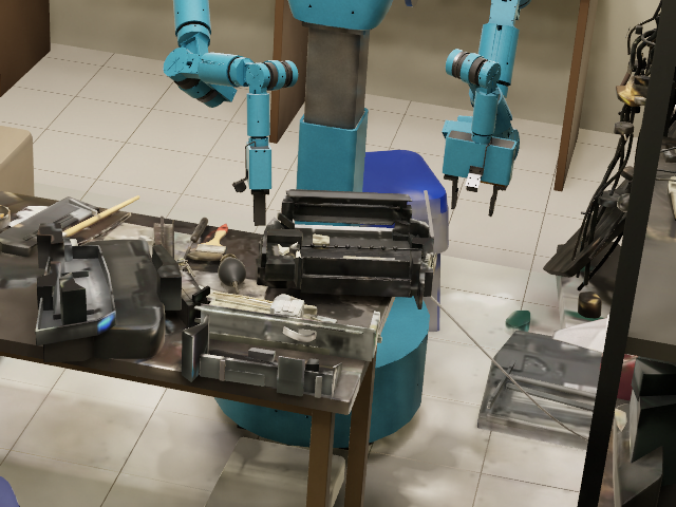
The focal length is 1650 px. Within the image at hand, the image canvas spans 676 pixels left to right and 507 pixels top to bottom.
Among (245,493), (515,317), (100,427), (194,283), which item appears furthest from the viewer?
(515,317)

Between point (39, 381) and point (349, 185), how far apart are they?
1.05 m

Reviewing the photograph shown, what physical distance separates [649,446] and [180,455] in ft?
4.73

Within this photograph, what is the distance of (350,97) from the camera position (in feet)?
12.68

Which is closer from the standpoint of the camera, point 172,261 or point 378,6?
point 172,261

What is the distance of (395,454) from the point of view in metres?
4.22

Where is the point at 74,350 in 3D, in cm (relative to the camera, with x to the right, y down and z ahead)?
(-50.9, 18.7, 318.7)

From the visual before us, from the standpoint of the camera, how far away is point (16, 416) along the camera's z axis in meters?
4.25

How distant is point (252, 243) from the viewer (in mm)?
3649

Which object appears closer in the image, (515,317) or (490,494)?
(490,494)

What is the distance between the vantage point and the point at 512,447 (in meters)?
4.28

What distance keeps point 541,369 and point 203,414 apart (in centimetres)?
91.9

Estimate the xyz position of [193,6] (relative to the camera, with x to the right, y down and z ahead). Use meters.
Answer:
(-0.328, -0.561, 3.753)

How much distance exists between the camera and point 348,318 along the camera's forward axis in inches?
133.85

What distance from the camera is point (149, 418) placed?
14.042 feet

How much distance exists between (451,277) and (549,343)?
0.57 m

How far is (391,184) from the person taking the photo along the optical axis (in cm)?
458.3
